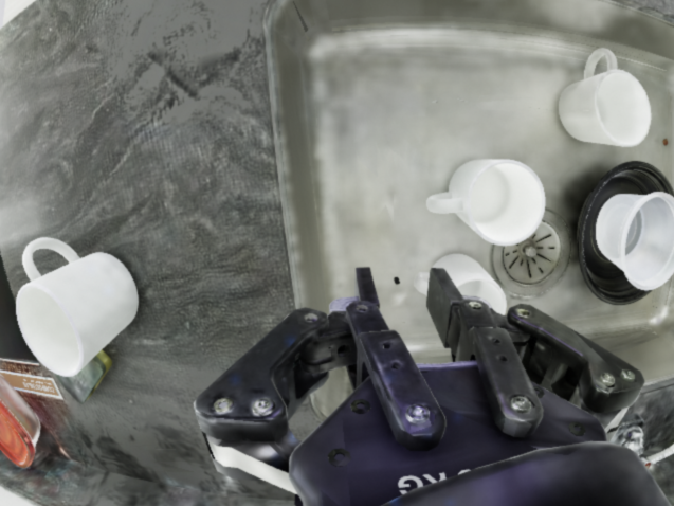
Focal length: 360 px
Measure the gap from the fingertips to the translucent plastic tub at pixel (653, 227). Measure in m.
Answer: 0.425m
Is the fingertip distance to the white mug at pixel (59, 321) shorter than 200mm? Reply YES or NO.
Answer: NO
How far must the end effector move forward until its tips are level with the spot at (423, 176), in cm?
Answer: 23.1cm
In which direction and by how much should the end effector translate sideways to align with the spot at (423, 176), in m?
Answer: right by 0.067m
